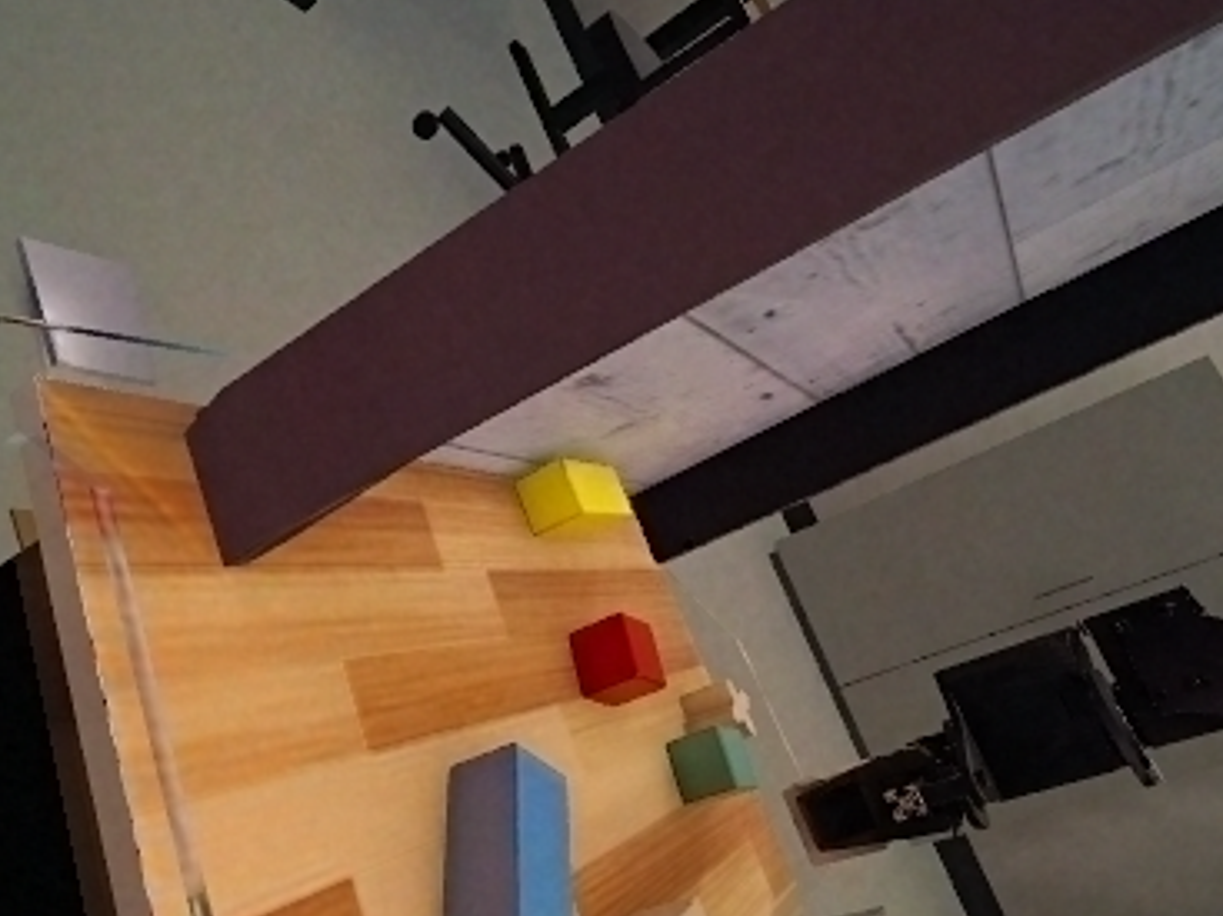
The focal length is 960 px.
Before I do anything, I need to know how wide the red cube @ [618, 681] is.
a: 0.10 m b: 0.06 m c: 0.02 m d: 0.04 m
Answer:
d: 0.04 m
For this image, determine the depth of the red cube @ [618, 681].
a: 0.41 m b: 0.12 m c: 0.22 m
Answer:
a: 0.41 m
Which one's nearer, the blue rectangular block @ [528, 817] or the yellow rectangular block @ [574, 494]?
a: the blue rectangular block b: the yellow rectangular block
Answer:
a: the blue rectangular block
